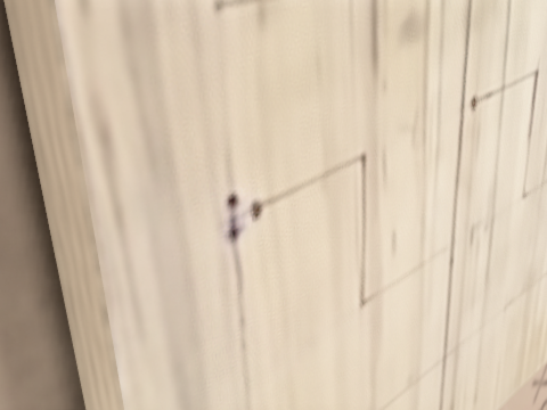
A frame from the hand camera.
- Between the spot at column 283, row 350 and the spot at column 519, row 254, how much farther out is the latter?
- ~9.1 centimeters
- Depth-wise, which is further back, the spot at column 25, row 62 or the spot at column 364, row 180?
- the spot at column 364, row 180
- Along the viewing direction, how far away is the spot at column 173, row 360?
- ~16.1 centimeters
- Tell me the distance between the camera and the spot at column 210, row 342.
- ~16.8 centimeters
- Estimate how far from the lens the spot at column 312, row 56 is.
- ~16.5 centimeters
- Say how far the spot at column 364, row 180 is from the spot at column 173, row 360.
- ~6.9 centimeters
